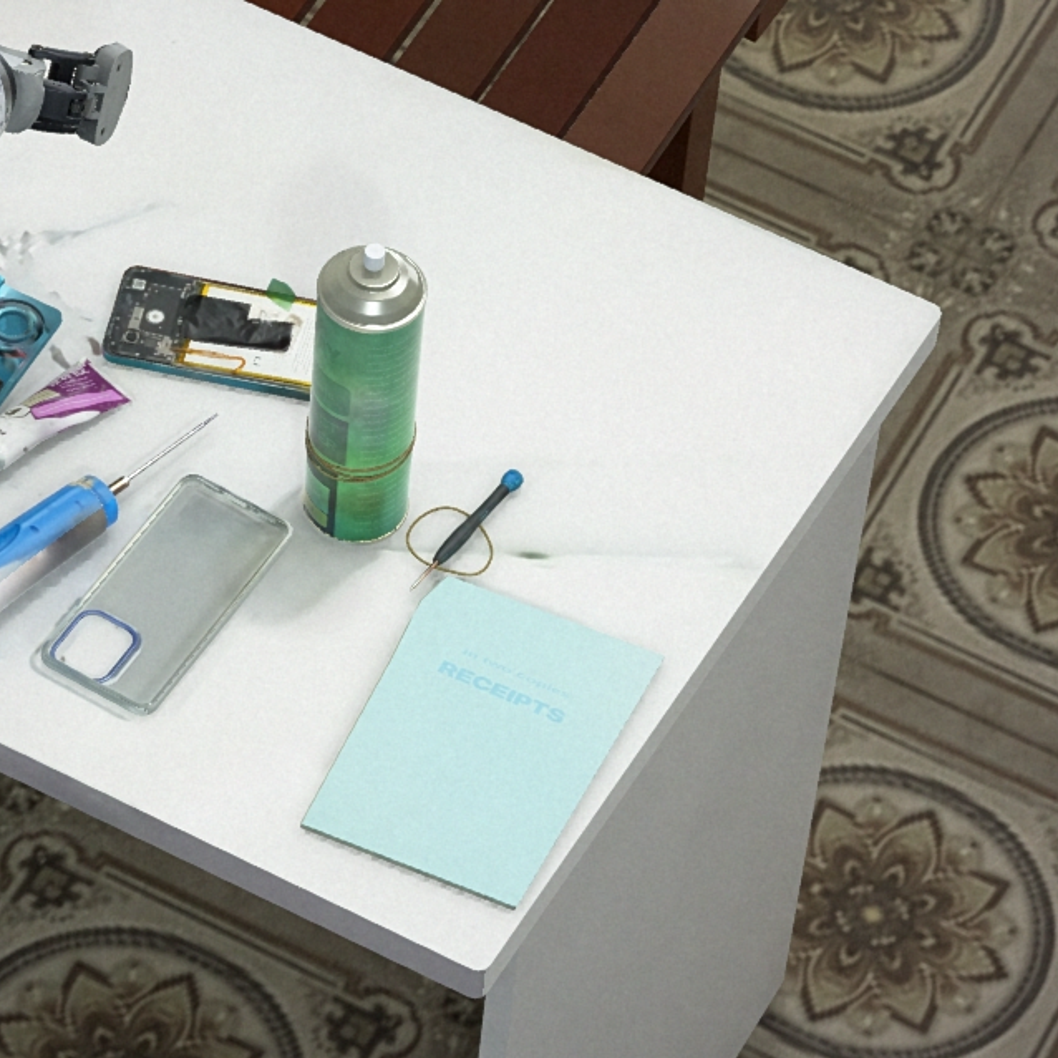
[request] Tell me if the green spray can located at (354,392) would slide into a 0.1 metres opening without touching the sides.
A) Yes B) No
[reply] A
